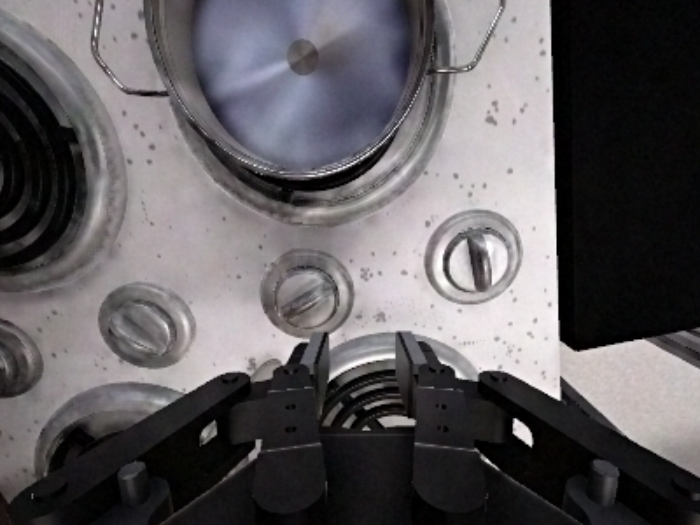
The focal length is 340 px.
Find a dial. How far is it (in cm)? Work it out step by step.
Location: (478, 259)
Edges: (451, 284), (500, 236)
Size in the image = sqrt((500 - 451)^2 + (284 - 236)^2) = 69 px
True size ≈ 3.5 cm
Distance = focal length * true size / size in the image = 340 * 3.5 / 69 = 17.2 cm
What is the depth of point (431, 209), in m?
0.183
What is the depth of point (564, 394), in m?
0.456
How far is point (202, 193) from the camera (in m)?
0.178
